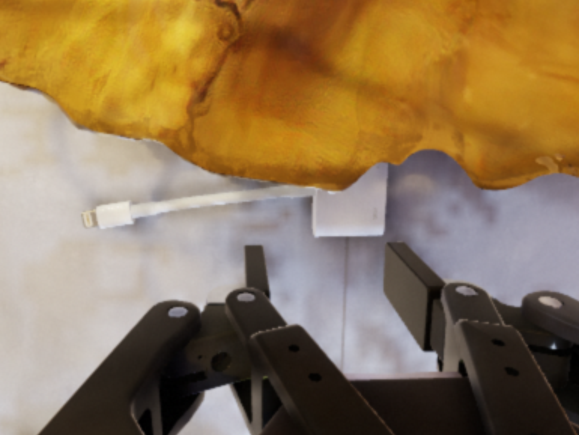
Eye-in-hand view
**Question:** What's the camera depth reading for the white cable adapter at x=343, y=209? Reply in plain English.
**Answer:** The camera sees the white cable adapter at x=343, y=209 at a depth of 16.2 centimeters.

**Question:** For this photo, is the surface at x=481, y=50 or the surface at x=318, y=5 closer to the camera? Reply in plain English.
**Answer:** Of the surface at x=481, y=50 and the surface at x=318, y=5, the camera is closer to the surface at x=318, y=5.

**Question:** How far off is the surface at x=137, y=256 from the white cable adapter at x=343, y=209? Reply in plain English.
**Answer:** The white cable adapter at x=343, y=209 and the surface at x=137, y=256 sit about 8.5 centimeters from each other.

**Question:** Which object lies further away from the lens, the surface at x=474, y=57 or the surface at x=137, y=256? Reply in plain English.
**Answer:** Of the surface at x=474, y=57 and the surface at x=137, y=256, the one sitting further away is the surface at x=137, y=256.

